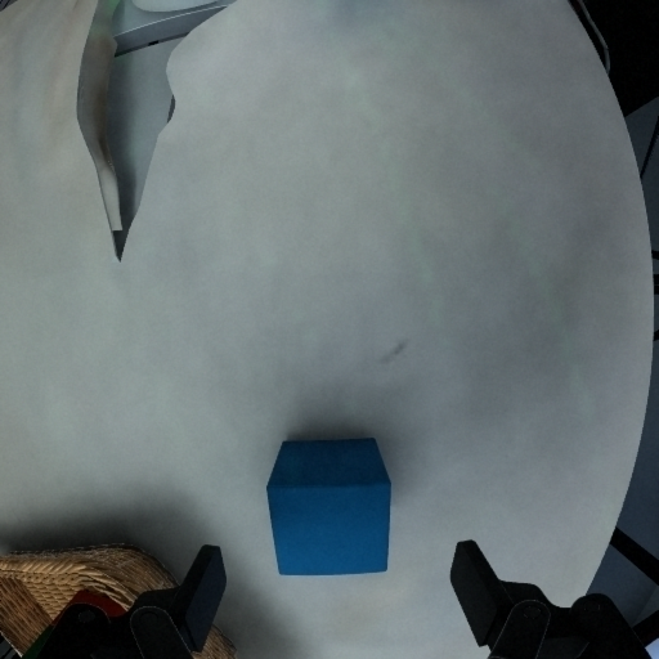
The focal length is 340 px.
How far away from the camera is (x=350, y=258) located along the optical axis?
0.164 m

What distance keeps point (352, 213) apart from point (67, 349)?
0.624ft

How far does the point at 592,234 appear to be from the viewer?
16.3 centimetres

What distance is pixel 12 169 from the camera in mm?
150

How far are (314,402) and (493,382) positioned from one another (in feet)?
0.320

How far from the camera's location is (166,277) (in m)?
0.165

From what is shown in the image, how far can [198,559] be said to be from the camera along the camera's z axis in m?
0.089

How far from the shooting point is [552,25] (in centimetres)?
15.3

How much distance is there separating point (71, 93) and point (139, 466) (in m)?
0.234

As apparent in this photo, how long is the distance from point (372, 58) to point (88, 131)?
7.08 inches

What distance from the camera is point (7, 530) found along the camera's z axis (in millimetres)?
177

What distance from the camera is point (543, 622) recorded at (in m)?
0.050

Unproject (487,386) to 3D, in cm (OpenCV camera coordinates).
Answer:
(8.6, 3.1, 16.8)

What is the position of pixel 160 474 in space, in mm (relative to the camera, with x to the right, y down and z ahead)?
(-101, 86, 171)
